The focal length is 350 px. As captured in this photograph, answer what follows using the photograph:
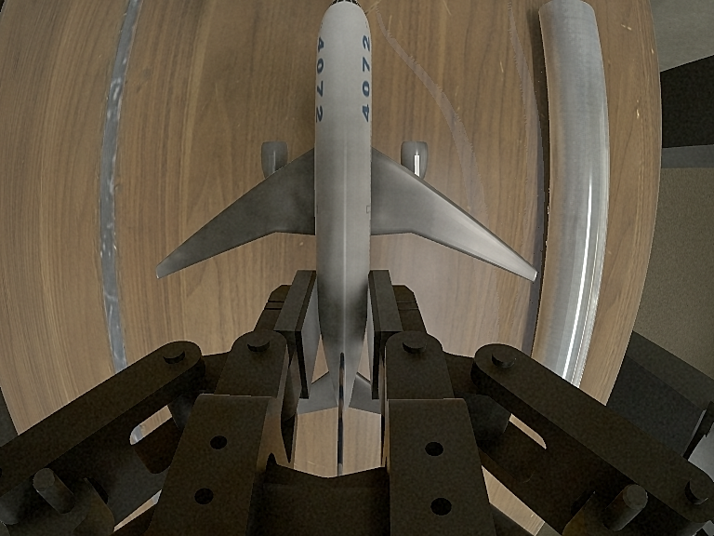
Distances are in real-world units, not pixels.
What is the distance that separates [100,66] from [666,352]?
92.6 cm

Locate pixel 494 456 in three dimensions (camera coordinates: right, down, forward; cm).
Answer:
(3.0, 4.1, 6.4)

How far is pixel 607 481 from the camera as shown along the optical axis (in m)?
0.04

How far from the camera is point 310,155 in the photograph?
102mm

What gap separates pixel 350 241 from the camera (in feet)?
0.32

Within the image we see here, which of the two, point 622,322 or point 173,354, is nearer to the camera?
point 173,354

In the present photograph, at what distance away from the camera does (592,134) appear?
17.6cm

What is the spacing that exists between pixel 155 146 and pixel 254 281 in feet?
0.43

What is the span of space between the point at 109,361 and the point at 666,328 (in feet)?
6.33

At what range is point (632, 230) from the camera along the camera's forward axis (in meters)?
0.23

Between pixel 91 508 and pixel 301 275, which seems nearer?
pixel 91 508

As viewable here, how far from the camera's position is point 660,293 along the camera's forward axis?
3.740 feet

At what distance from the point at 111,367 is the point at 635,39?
57.1cm

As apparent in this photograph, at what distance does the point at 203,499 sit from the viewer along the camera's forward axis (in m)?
0.04

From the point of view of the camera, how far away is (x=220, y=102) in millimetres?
217

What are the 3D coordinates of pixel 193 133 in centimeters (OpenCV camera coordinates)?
(-11.8, -9.7, 22.2)

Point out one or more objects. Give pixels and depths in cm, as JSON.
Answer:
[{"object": "toy aeroplane", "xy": [339, 166], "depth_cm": 9.2}]

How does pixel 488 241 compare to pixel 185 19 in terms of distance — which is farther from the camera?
pixel 185 19
